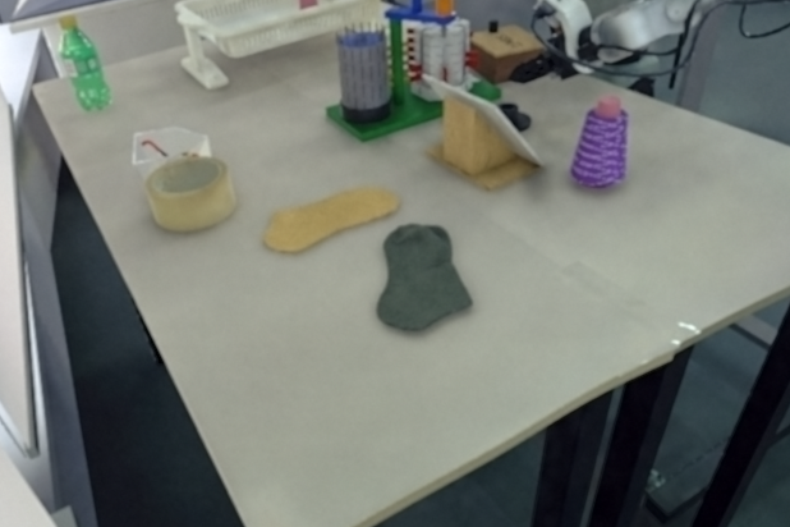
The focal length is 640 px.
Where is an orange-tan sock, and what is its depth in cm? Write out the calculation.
Location: (290, 235)
Opposite edges: (263, 238), (397, 199)
Span in pixels = √((397 - 263)² + (238 - 199)²) = 140 px
Actual span ≈ 17.7 cm
Distance = focal length · actual span / span in pixels = 640 · 17.7 / 140 = 80.9 cm
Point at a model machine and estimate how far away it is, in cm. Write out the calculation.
Location: (384, 87)
Opposite edges: (384, 11), (420, 123)
Span in pixels = √((420 - 384)² + (123 - 11)²) = 118 px
Actual span ≈ 16.8 cm
Distance = focal length · actual span / span in pixels = 640 · 16.8 / 118 = 91.1 cm
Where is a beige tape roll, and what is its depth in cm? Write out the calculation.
Location: (192, 182)
Opposite edges: (152, 206), (230, 180)
Span in pixels = √((230 - 152)² + (206 - 180)²) = 82 px
Actual span ≈ 10.3 cm
Distance = focal length · actual span / span in pixels = 640 · 10.3 / 82 = 80.4 cm
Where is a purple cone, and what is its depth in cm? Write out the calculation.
Location: (593, 168)
Opposite edges: (596, 187), (602, 97)
Span in pixels = √((602 - 596)² + (187 - 97)²) = 90 px
Actual span ≈ 10.4 cm
Distance = focal length · actual span / span in pixels = 640 · 10.4 / 90 = 74.0 cm
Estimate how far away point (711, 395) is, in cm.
147.2
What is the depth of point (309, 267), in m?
0.717
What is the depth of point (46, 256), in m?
2.136
